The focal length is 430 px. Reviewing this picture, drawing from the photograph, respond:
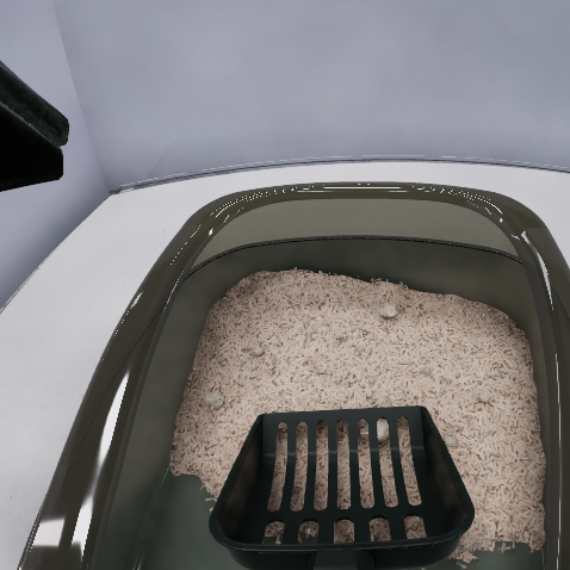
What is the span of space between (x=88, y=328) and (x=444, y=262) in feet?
1.068

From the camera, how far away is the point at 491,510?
179mm

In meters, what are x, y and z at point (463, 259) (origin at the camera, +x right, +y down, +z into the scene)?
(0.122, -0.022, 0.286)

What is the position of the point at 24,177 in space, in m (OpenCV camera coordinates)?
(-0.108, -0.051, 0.158)

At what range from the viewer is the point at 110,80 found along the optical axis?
0.658 meters

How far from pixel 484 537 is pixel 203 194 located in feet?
1.865

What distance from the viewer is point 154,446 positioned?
24.1 cm

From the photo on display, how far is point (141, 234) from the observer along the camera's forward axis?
21.90 inches

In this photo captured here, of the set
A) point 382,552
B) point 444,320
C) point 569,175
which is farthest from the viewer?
point 569,175

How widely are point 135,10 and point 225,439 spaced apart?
66.9 cm

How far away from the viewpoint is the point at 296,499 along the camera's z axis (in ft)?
0.685

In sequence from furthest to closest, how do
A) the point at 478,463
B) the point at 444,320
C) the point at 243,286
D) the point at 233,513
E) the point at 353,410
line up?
the point at 243,286 → the point at 444,320 → the point at 353,410 → the point at 478,463 → the point at 233,513

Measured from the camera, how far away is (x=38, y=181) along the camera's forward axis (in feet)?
0.533

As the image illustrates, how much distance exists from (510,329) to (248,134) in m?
0.544

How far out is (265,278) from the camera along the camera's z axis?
325 mm

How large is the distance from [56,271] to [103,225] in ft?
0.380

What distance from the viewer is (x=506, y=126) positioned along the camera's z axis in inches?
23.14

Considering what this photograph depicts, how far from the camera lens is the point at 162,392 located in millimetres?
261

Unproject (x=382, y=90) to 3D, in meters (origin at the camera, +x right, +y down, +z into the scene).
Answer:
(0.132, -0.300, 0.604)

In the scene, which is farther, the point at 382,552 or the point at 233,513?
the point at 233,513

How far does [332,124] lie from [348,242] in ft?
1.340

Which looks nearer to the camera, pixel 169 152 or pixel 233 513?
pixel 233 513
